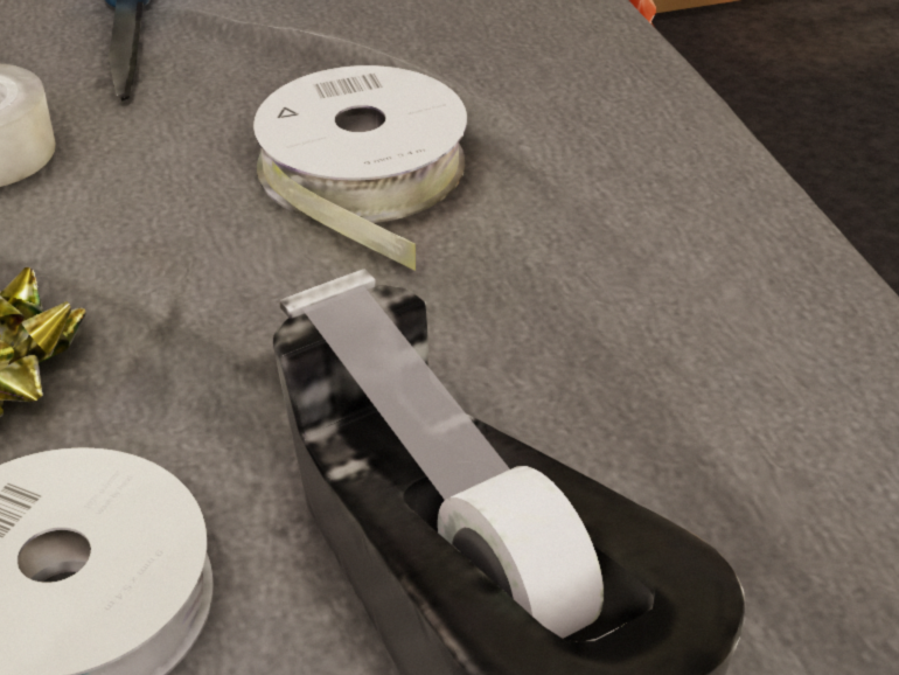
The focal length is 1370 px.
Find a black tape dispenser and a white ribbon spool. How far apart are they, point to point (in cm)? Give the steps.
Black tape dispenser: at (396, 484), depth ≈ 35.0 cm
White ribbon spool: at (362, 122), depth ≈ 54.5 cm
Gap across the image ≈ 12.8 cm
Depth gap = 54.5 − 35.0 = 19.5 cm
Distance = √(gap across the image² + depth gap²) = √(12.8² + 19.5²) = 23.3 cm
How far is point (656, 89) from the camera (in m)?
0.580
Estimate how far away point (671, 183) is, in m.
0.526
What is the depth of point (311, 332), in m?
0.364
